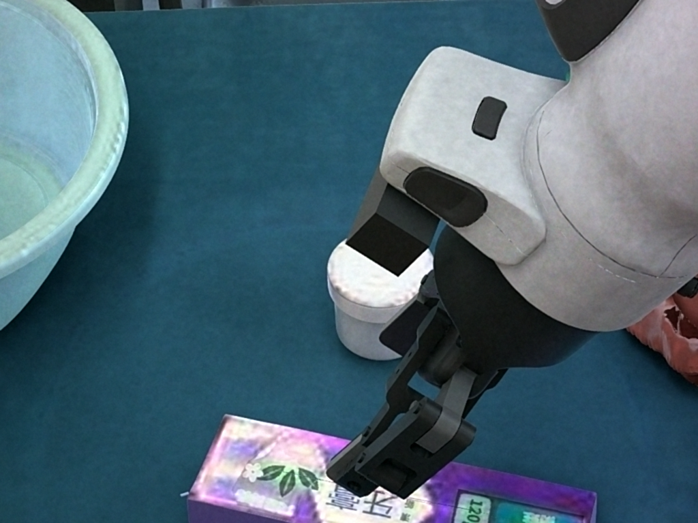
Which lies at the greater depth: point (508, 353) or point (388, 373)?
=> Point (388, 373)
Does point (69, 134) appear deeper in the image than point (478, 159)?
=> Yes
Point (403, 417) is how far from the camera, in cm?
=> 96.1 cm
What depth would a depth sensor at the camera report for point (548, 376), in cm?
=> 120.8 cm
What's the 3D distance point (388, 373) to point (69, 134), in cm?
=> 22.8 cm
How far off is point (686, 344) from whoever took this picture, in cm?
=> 118.4 cm
Compute the norm of the vector from point (403, 417) to point (478, 159). (Unit: cm)
=> 12.7 cm
